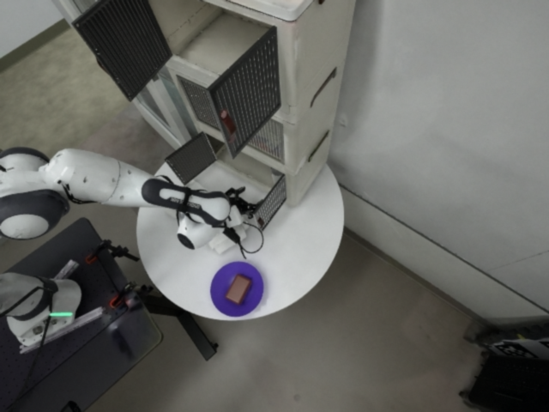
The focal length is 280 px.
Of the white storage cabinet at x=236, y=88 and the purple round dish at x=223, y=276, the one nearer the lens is the white storage cabinet.
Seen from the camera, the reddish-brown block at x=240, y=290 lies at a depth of 1042 mm.
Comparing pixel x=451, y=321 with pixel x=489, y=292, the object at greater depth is pixel x=451, y=321.
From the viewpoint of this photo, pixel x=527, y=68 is 581 mm away.
